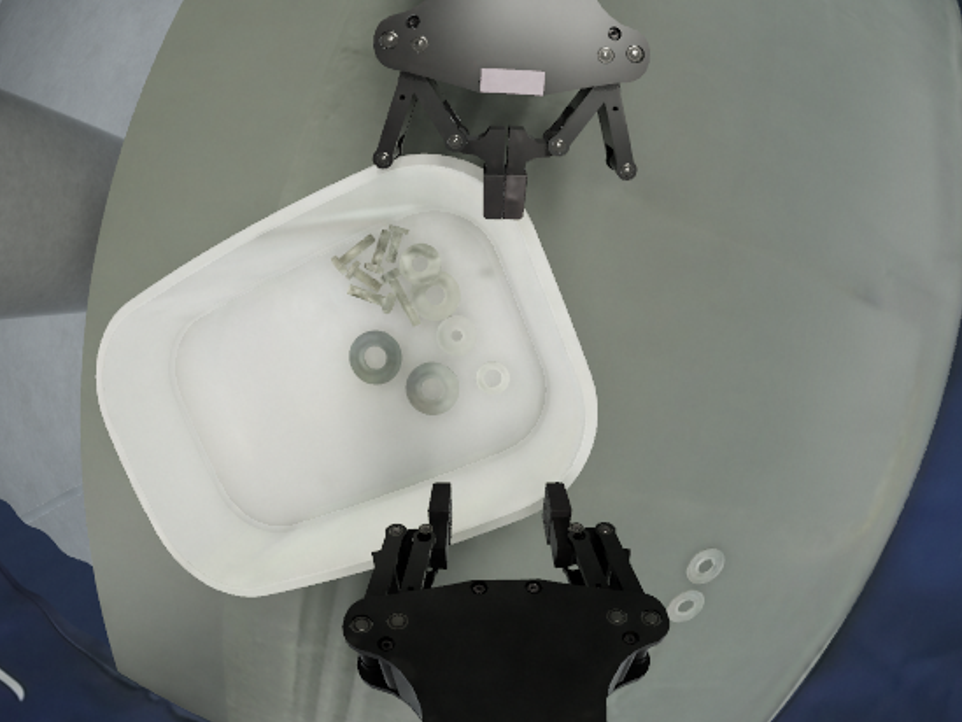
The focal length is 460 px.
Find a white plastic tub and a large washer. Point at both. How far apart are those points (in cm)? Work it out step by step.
White plastic tub: pixel (251, 475), depth: about 24.5 cm
Large washer: pixel (361, 367), depth: about 23.8 cm
Gap across the image: about 10.5 cm
Depth gap = 24.5 - 23.8 = 0.7 cm
Straight-line distance = sqrt(gap across the image^2 + depth gap^2) = sqrt(10.5^2 + 0.7^2) = 10.5 cm
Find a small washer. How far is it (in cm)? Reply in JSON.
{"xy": [444, 340], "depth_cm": 23.9}
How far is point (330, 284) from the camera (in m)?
0.238
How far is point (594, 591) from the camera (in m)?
0.118
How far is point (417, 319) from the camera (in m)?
0.236
